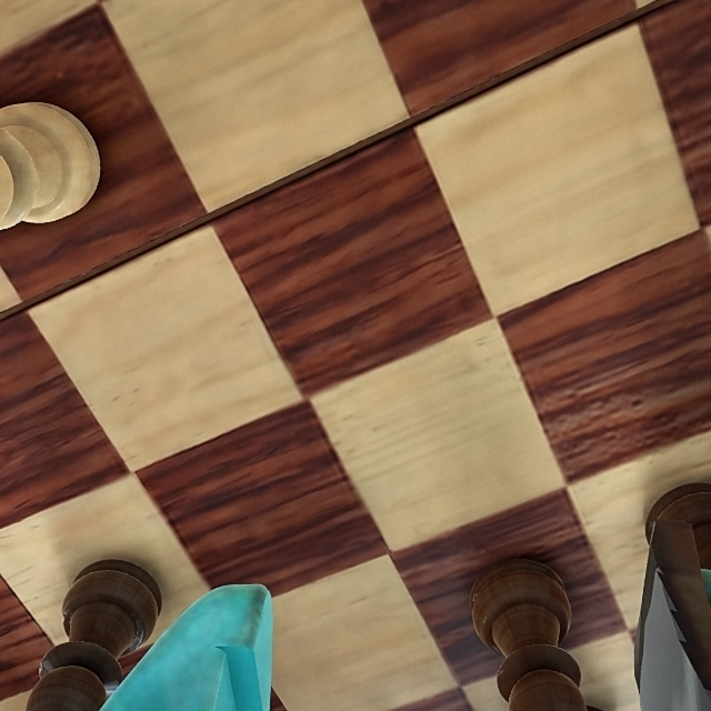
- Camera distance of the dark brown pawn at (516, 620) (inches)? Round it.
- 5 in
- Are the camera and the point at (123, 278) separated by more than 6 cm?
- yep
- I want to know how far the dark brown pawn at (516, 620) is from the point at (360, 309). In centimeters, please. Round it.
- 5 cm
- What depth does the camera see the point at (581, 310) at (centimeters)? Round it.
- 11 cm
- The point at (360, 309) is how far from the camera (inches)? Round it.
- 4 in
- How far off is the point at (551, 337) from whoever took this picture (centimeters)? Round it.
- 11 cm
